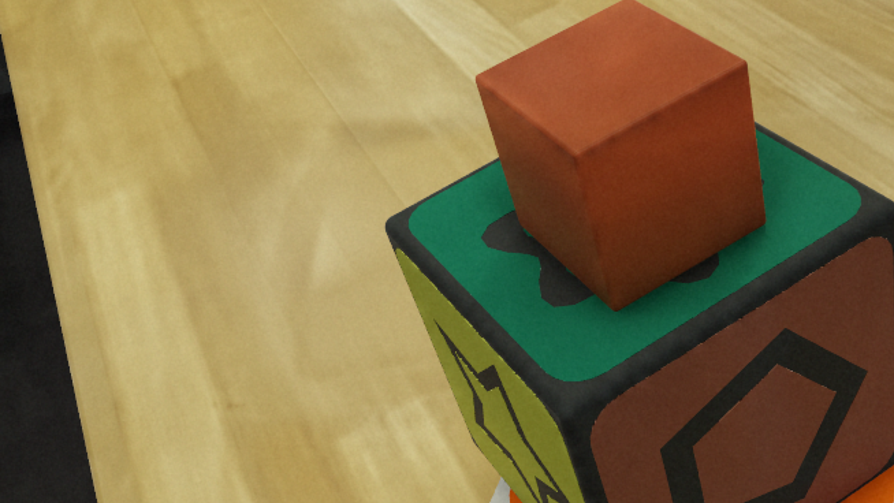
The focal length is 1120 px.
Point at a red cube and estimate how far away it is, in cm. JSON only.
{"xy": [621, 153], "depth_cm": 12.8}
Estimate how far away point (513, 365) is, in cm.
14.2
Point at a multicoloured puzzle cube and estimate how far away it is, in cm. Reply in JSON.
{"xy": [603, 450], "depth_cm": 13.9}
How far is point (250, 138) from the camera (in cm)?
44.8
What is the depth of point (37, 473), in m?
1.452
